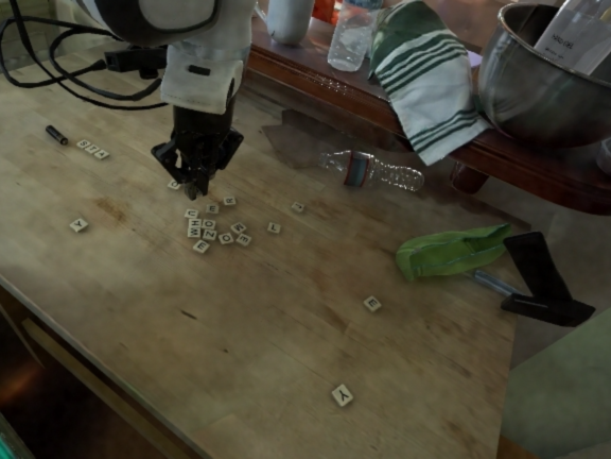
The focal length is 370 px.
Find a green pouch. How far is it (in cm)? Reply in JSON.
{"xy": [449, 260], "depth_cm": 60.3}
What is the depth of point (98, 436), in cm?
115.8
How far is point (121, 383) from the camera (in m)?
0.409
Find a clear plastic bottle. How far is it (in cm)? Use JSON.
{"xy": [365, 172], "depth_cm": 66.9}
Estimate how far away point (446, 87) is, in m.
0.585
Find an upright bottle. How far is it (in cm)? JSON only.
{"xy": [348, 58], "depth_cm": 64.6}
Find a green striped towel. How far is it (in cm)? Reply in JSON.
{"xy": [398, 38], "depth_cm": 60.1}
